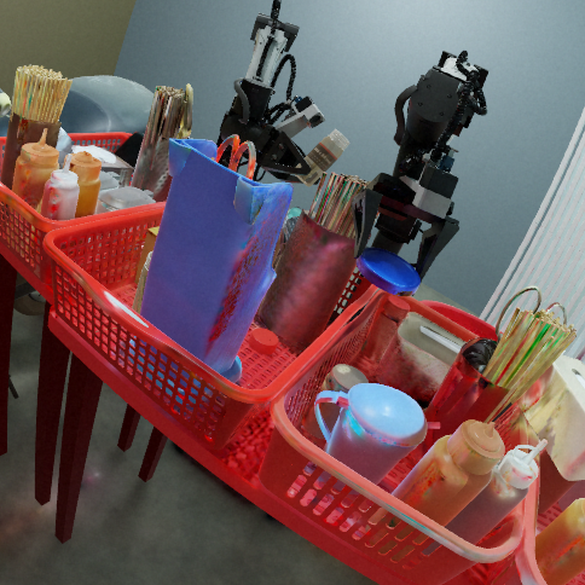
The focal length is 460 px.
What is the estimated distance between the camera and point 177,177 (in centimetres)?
43.4

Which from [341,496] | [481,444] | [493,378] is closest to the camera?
[481,444]

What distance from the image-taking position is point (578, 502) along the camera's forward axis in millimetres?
387

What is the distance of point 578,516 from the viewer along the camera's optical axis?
14.46 inches

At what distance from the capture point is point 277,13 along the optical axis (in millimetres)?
804

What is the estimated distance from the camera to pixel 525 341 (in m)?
0.487

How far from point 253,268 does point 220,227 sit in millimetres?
63

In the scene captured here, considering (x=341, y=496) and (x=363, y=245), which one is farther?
(x=363, y=245)

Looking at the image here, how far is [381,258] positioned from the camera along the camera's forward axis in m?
0.549

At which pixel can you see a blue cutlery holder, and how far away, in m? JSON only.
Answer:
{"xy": [216, 276], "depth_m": 0.437}

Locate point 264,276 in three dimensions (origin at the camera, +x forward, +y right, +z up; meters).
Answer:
(0.494, -0.030, 0.017)

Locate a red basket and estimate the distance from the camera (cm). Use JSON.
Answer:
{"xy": [281, 452], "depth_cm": 43.8}

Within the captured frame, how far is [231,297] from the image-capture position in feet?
1.518

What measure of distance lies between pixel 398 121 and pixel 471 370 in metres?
0.309

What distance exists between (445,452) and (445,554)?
0.346 ft

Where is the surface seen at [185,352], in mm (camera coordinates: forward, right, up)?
(429, -100, -58)

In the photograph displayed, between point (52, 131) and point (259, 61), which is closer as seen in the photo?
point (52, 131)

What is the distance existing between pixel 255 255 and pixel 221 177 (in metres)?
0.088

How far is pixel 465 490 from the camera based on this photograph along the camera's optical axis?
0.374m

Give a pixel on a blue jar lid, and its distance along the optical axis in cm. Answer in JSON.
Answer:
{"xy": [391, 266], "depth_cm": 53.9}
